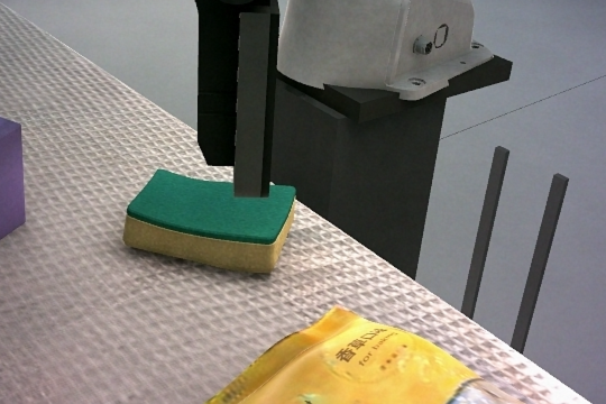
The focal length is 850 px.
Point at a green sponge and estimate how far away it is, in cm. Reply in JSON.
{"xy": [167, 203], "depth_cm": 52.6}
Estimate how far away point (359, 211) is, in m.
0.803
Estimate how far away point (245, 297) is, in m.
0.495
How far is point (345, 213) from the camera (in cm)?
79.0
